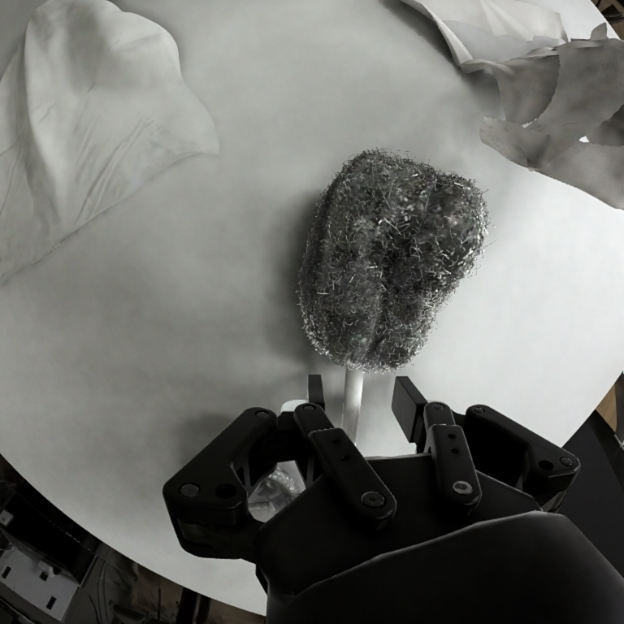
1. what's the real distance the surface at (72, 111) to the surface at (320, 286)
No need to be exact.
It's about 0.20 metres.
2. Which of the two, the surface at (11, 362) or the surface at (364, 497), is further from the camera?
the surface at (11, 362)
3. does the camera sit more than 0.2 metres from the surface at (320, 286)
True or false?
False.
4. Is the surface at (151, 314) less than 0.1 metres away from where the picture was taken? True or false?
False.
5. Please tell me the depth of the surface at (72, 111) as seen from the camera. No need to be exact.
Looks like 0.12 metres.
